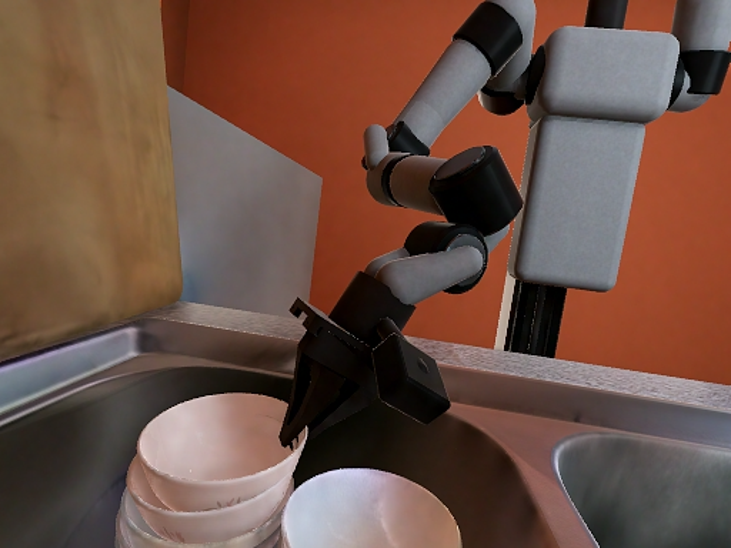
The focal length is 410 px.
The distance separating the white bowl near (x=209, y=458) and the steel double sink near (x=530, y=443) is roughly 10.0 inches.
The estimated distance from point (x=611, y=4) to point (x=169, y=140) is 27.9 inches.
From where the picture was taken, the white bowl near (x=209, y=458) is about 13.2 inches away.
